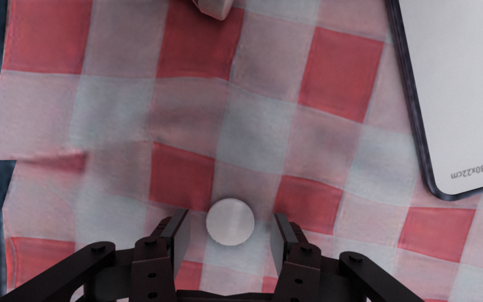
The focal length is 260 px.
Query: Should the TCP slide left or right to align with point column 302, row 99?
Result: Looks like right.
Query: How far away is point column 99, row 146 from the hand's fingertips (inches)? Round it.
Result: 4 in, roughly.
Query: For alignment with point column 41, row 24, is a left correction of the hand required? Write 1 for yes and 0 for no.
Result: 1
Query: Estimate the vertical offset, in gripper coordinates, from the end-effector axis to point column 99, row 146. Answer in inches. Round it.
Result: You'd move 2 in up.
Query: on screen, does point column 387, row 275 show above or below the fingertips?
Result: Point column 387, row 275 appears below the fingertips in the image.
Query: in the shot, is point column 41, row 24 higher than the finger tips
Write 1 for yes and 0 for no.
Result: 1.
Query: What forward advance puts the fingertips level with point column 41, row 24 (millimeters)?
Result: It's 15 mm.
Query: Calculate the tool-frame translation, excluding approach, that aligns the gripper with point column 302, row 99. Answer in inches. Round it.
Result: Move 2 in right and 3 in up.
